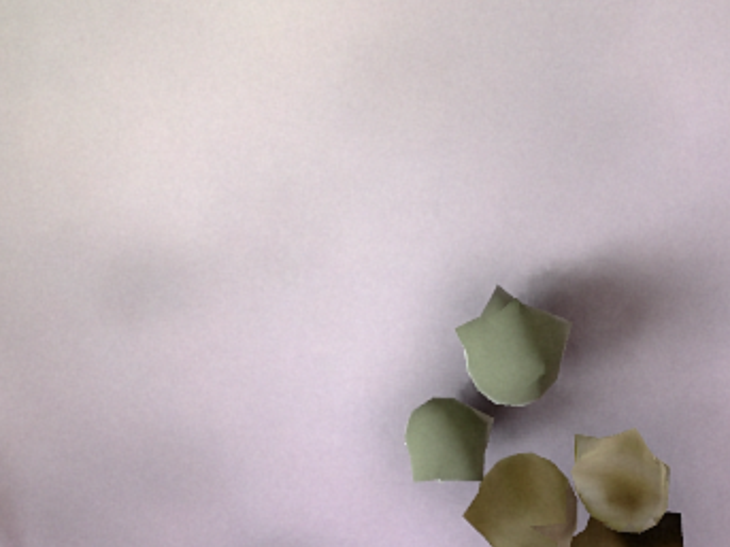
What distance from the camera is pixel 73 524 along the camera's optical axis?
0.412 ft

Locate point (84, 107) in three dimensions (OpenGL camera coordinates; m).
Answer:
(-0.034, 0.020, -0.105)

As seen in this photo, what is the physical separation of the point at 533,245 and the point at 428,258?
14mm

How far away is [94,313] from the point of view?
4.49 inches

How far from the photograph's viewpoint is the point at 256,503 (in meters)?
0.126

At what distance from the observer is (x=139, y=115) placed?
0.346 feet

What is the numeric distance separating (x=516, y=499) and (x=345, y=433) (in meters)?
0.025

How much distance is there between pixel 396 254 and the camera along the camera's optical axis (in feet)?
0.372

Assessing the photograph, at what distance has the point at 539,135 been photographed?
4.28 inches

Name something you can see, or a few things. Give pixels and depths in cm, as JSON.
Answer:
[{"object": "green seed pod", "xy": [499, 367], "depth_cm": 10.6}]

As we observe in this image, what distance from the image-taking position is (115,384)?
118mm

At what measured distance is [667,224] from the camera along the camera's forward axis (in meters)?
0.114

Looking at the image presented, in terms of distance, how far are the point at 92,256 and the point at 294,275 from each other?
0.026 metres

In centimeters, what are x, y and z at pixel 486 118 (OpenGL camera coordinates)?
(1.5, 1.9, -10.8)

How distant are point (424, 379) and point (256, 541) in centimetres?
3.6
